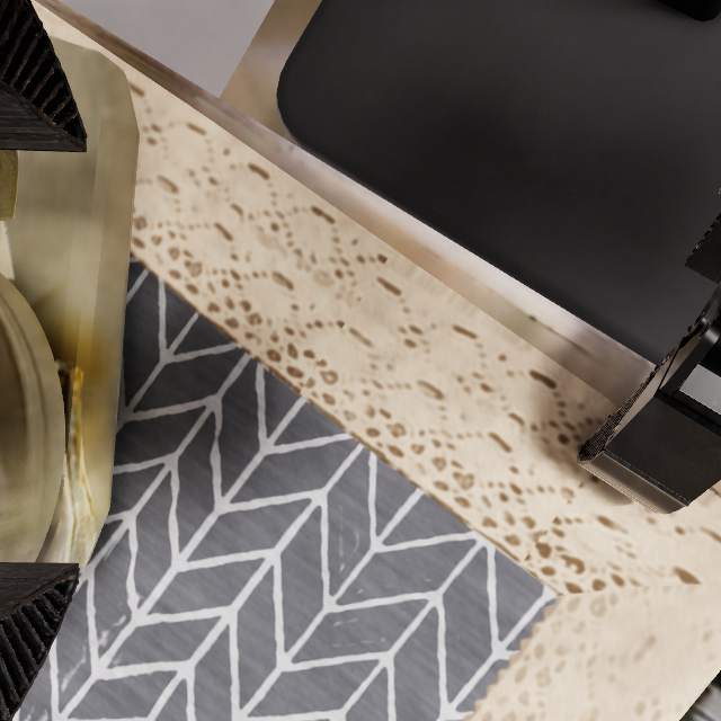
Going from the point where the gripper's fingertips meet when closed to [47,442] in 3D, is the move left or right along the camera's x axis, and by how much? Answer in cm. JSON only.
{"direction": "left", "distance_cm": 2.7}

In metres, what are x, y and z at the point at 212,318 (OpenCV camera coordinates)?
(-0.057, -0.016, 0.282)

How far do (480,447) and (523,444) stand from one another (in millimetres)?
15

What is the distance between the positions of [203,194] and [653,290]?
543 mm

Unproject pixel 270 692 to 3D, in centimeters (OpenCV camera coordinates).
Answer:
(-3.4, 12.5, 27.8)

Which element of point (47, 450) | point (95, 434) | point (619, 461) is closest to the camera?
point (619, 461)

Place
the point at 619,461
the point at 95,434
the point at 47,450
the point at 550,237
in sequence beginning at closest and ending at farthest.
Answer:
1. the point at 619,461
2. the point at 47,450
3. the point at 95,434
4. the point at 550,237

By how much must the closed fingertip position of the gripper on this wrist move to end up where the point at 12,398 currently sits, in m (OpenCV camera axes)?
(-0.032, 0.013, 0.039)

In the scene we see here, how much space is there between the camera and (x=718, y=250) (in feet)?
0.97

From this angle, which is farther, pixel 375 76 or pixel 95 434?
pixel 375 76

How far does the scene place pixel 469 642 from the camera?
26.0 cm

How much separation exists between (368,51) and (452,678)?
671mm

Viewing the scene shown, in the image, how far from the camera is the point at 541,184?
0.73 metres

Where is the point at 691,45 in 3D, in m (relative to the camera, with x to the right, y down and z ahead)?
(0.313, -0.298, 0.696)

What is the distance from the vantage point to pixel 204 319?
28.3cm

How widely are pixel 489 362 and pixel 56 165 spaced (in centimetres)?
17.0

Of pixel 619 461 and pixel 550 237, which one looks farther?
pixel 550 237

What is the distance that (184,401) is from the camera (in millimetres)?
286

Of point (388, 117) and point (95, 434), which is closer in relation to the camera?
point (95, 434)

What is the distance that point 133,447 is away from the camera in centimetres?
29.1

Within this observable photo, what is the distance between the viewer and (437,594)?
0.26 metres

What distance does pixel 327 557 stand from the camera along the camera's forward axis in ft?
0.89

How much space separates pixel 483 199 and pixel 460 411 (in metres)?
0.52

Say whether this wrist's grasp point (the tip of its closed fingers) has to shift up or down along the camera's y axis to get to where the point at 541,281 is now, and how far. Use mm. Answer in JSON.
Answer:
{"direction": "up", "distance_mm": 78}

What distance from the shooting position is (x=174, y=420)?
287mm

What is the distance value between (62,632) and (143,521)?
0.196ft

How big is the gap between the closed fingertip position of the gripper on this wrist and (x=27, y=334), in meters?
0.07
